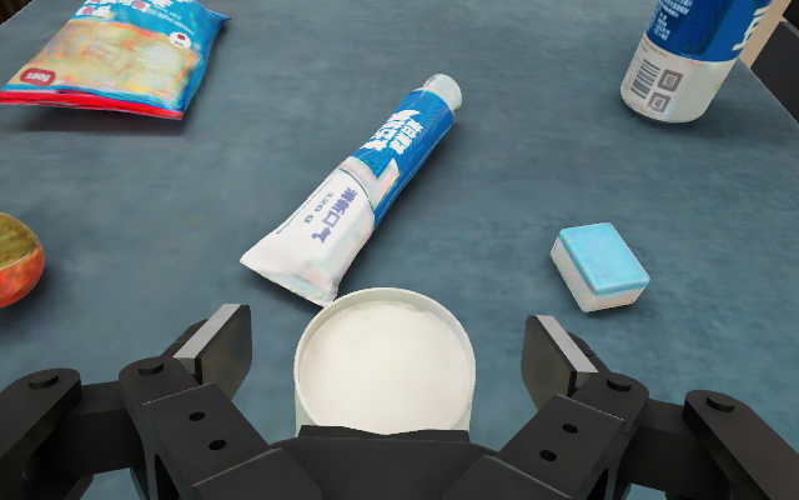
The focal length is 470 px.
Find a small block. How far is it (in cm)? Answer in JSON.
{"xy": [597, 254], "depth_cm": 24.8}
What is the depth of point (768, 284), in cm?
26.8
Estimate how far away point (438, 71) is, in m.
0.410
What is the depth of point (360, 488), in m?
0.071
